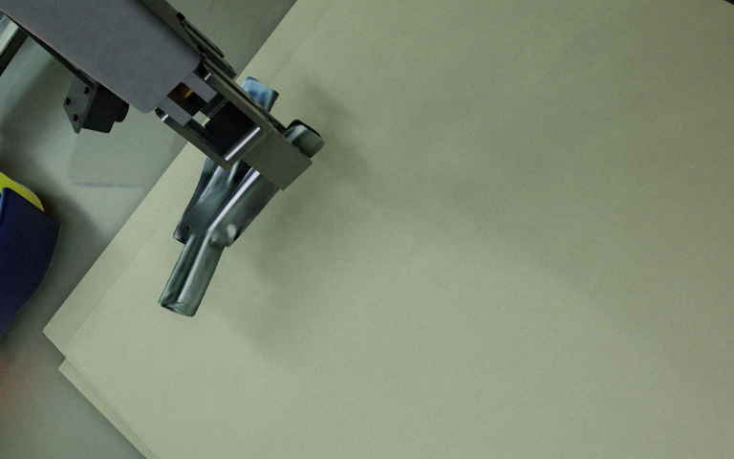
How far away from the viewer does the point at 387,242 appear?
65.4 cm

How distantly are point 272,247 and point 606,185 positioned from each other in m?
0.205

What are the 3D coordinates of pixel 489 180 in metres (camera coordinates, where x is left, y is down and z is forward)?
(-0.069, -0.028, 0.639)

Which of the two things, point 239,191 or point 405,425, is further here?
point 239,191

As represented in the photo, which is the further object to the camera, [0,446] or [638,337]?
[0,446]

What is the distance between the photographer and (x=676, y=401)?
0.548 metres

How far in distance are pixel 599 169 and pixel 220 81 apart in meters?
0.209

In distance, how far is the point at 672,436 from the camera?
543 mm

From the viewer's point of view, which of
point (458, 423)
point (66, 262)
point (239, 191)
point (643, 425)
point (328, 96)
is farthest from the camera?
point (66, 262)

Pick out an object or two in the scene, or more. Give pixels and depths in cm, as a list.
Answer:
- beige sheet (102, 284): 74.2 cm

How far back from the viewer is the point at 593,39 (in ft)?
2.107

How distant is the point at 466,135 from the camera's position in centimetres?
65.7

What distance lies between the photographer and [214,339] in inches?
26.93

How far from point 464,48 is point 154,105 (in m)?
0.220

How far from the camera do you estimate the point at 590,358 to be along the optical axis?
1.888ft

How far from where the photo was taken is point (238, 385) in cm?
66.4

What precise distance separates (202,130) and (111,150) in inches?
9.08

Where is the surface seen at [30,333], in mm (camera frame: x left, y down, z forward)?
(228, 70, 769)
